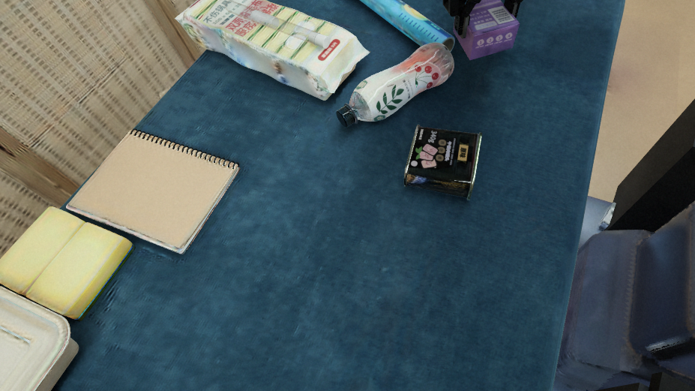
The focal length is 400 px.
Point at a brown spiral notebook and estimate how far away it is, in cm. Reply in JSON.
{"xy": [142, 192], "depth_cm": 59.1}
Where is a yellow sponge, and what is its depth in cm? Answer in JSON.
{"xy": [95, 244], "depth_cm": 53.1}
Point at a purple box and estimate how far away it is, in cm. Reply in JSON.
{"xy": [488, 35], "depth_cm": 55.8}
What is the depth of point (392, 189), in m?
0.589
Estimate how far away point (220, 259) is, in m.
0.546
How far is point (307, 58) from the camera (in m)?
0.639
